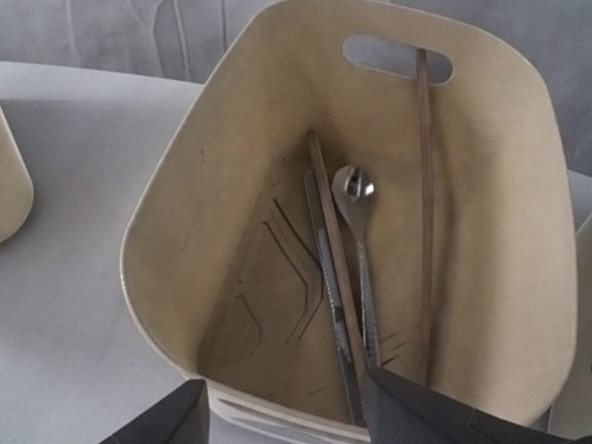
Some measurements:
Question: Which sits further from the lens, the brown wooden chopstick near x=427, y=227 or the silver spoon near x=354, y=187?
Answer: silver spoon

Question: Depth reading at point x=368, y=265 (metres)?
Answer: 0.330

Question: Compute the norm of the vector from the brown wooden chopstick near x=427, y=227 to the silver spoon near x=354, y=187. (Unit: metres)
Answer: 0.091

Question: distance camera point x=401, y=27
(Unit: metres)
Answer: 0.282

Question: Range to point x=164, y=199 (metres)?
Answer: 0.192

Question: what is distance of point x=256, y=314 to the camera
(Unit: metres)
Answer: 0.303

